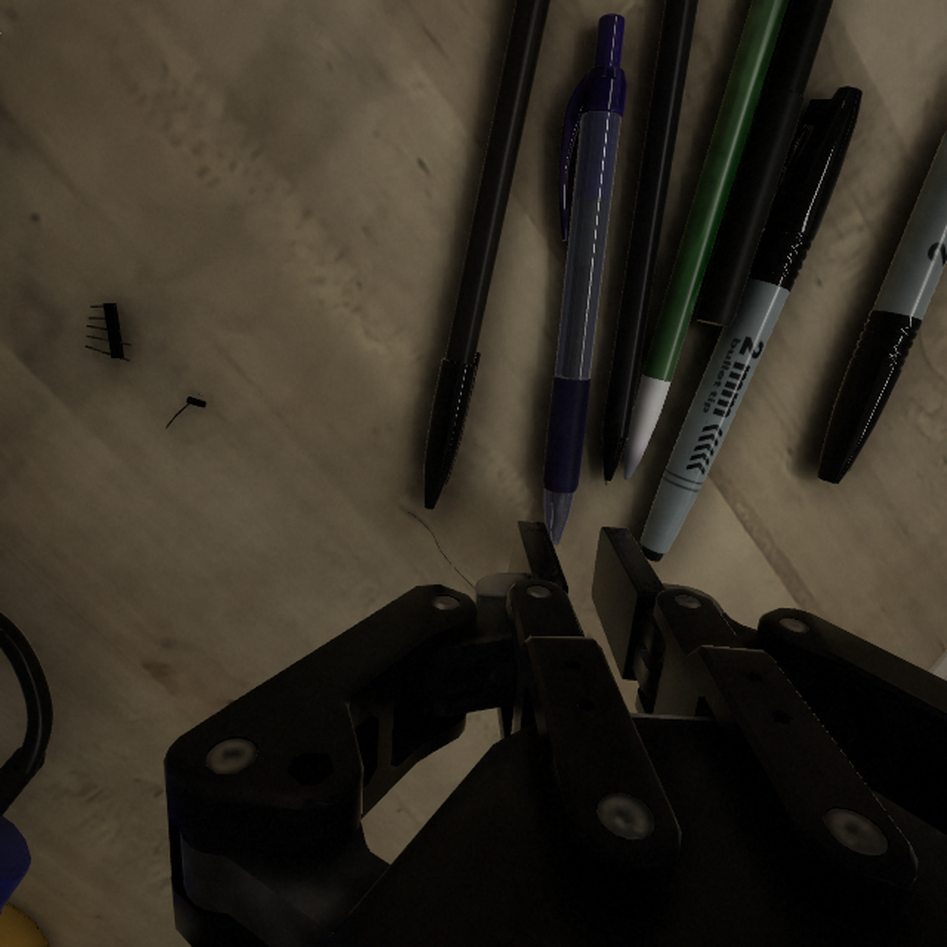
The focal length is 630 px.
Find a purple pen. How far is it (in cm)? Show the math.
Location: (597, 98)
Edges: (545, 519), (606, 14)
Apparent size = sqrt((606 - 545)^2 + (519 - 14)^2) = 509 px
Real size ≈ 13.2 cm
Depth = focal length * real size / apparent size = 630 * 13.2 / 509 = 16.3 cm
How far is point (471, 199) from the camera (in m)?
0.174
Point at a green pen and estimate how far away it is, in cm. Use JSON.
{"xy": [758, 19], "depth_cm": 15.7}
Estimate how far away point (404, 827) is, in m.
0.234
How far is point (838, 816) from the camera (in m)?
0.070
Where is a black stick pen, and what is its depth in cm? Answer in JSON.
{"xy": [611, 438], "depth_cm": 18.7}
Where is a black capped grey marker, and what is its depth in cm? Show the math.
Location: (694, 456)
Edges: (688, 411), (727, 429)
Apparent size = sqrt((727 - 688)^2 + (429 - 411)^2) = 43 px
Real size ≈ 1.2 cm
Depth = focal length * real size / apparent size = 630 * 1.2 / 43 = 17.6 cm
